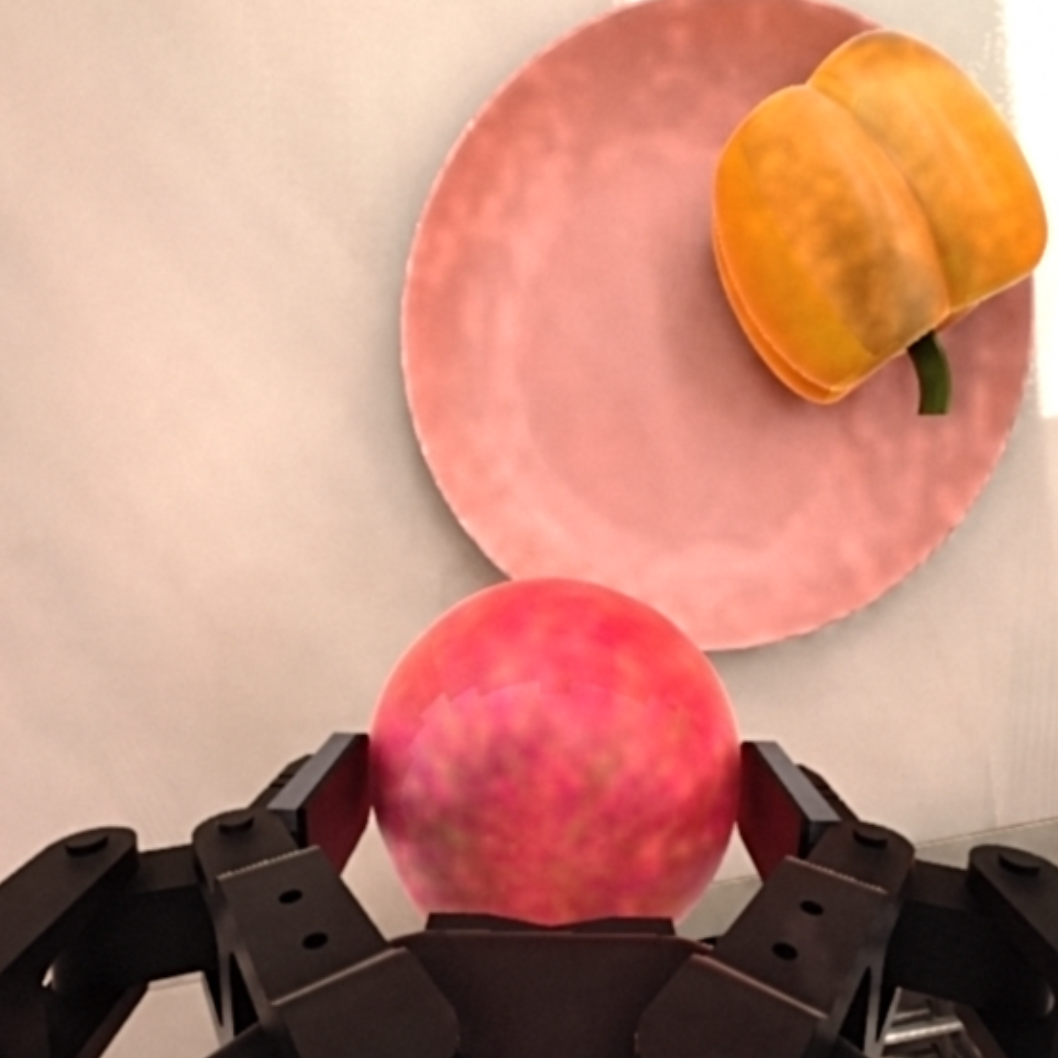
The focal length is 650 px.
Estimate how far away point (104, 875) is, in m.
0.087
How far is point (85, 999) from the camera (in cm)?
9.0
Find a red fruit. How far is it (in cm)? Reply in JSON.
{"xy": [617, 773], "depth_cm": 11.6}
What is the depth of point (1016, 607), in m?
0.247
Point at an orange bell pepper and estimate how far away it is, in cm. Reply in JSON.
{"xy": [879, 234], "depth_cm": 15.5}
